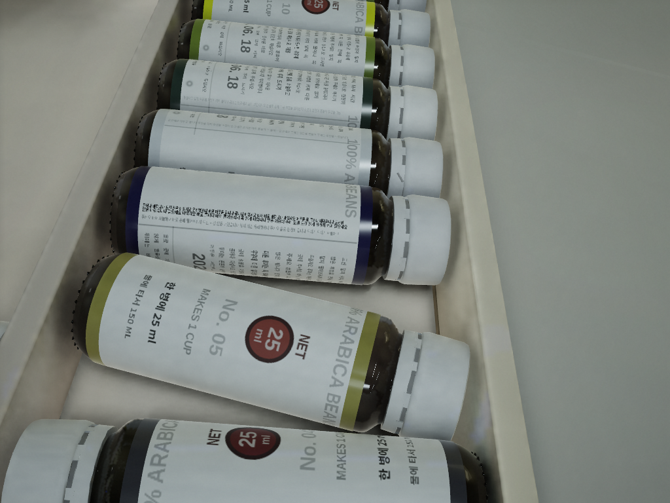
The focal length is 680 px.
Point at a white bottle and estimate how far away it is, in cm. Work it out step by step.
Location: (324, 216)
Endpoints: (110, 212), (391, 238)
Span in the image = √((391 - 110)² + (238 - 212)²) = 282 px
True span ≈ 6.4 cm
Depth = focal length × true span / span in the image = 680 × 6.4 / 282 = 15.4 cm
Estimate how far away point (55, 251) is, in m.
0.139
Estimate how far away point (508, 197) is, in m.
0.205
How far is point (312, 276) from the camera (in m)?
0.161
